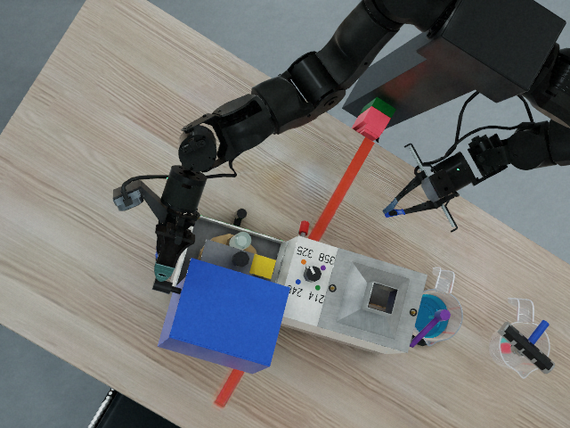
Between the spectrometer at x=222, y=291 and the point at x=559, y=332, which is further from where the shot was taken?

The point at x=559, y=332

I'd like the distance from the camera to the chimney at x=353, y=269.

2.17 m

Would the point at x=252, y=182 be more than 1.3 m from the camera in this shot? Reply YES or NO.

YES

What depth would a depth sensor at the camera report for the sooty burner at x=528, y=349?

2.28 m

